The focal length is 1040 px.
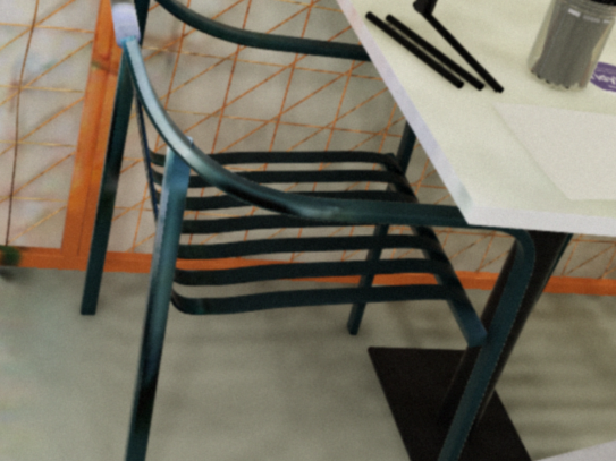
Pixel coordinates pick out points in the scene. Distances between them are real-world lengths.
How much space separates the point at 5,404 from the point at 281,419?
0.459 metres

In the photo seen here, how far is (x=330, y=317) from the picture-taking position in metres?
2.113

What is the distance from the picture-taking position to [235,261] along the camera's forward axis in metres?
2.133

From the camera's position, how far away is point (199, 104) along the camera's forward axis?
1919 millimetres

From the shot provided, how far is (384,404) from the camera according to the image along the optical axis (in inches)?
76.36

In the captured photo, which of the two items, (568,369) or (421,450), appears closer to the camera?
(421,450)

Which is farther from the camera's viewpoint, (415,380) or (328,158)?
(415,380)

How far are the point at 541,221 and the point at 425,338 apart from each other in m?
1.030

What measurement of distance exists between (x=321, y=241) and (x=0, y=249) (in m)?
0.722

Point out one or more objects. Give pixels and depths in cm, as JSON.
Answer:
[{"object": "black straw", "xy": [427, 13], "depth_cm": 144.0}]

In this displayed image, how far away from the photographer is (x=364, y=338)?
2087mm

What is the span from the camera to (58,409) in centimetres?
173.3

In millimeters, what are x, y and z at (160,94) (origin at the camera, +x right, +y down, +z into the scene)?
(-264, -245, 1888)

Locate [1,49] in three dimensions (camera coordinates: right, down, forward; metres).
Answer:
(-0.506, -0.301, 1.755)

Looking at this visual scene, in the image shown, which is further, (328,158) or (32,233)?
(32,233)

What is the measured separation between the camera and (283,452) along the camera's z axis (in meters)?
1.779

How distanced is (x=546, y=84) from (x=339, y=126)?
645 millimetres

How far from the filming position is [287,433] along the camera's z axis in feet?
5.965
